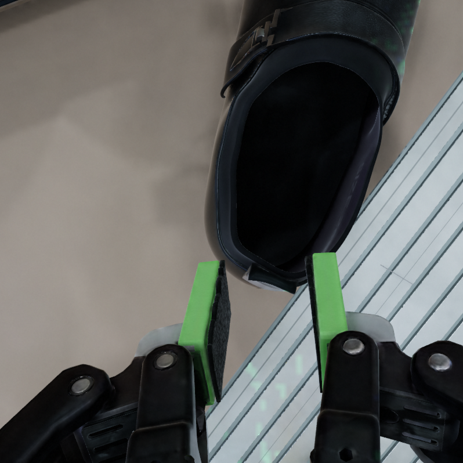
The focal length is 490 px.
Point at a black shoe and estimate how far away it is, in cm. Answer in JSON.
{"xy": [340, 83], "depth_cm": 27.6}
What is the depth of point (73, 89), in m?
0.299
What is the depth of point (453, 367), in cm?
10.6
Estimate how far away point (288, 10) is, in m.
0.227
